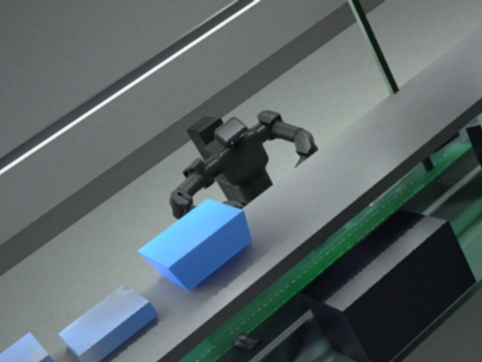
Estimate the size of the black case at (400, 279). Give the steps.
Actual size ~ 62.7 cm
Edge pixels: (328, 340), (455, 234)
Size in pixels = sqrt((455 - 328)**2 + (340 - 234)**2) = 165 px
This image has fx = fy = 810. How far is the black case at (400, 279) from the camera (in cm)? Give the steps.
Distance = focal length * actual size / size in pixels = 810 * 62.7 / 165 = 307.8 cm
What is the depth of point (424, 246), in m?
2.986
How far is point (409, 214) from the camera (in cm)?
319.5
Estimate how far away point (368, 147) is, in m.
3.536
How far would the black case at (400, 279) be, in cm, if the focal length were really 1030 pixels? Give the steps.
Distance = focal length * actual size / size in pixels = 1030 * 62.7 / 165 = 391.4 cm
